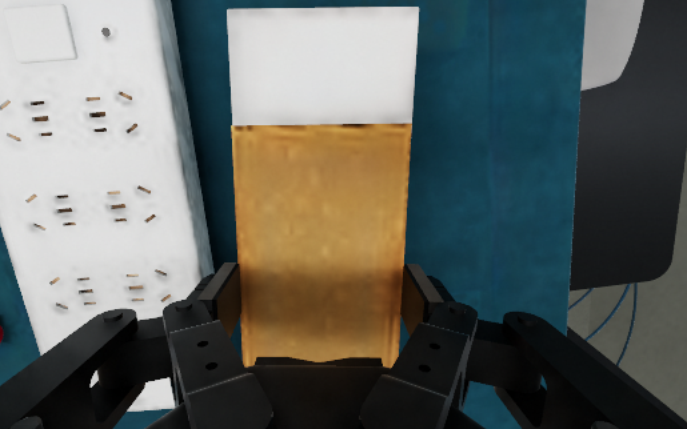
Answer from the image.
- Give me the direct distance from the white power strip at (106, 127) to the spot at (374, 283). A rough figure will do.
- Around 14 cm
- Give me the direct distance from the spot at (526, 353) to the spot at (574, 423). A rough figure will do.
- Around 2 cm
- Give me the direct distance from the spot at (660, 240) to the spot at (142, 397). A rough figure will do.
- Around 104 cm
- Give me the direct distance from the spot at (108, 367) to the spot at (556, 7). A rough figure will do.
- Around 24 cm
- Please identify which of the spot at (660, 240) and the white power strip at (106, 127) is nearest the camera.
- The white power strip at (106, 127)
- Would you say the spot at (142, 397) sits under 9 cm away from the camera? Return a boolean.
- False
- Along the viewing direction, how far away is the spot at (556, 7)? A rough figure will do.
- Around 18 cm
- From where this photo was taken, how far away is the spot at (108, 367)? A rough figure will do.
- Around 10 cm
